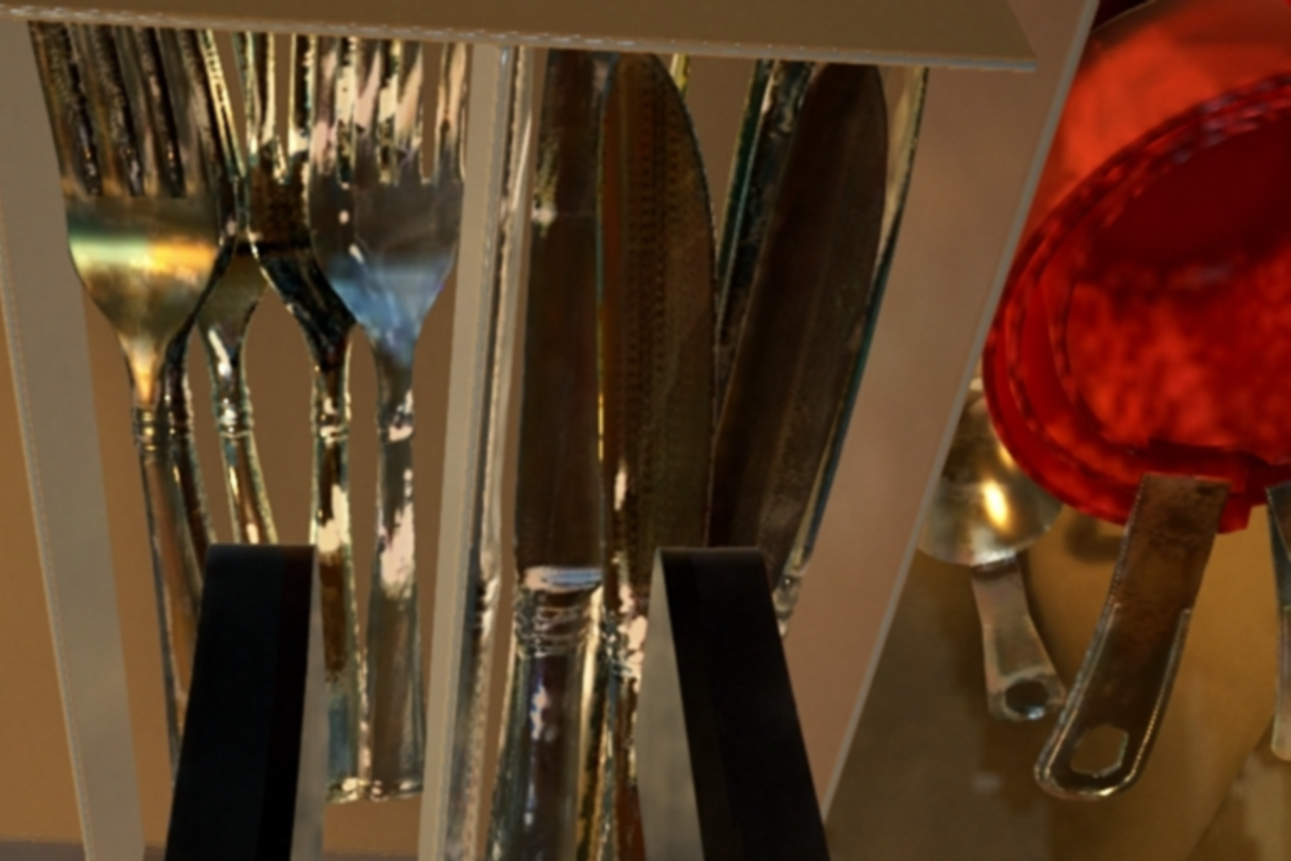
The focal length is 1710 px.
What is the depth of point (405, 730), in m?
0.38
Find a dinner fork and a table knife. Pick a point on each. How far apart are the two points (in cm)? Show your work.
Dinner fork: pixel (162, 283), depth ~ 29.1 cm
Table knife: pixel (750, 481), depth ~ 31.0 cm
Gap across the image ~ 10.9 cm
Depth gap = 31.0 - 29.1 = 1.9 cm
Distance = sqrt(gap across the image**2 + depth gap**2) = sqrt(10.9**2 + 1.9**2) = 11.1 cm
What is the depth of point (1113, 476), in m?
0.27
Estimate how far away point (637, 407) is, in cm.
29.0
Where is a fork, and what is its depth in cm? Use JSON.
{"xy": [416, 244], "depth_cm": 29.2}
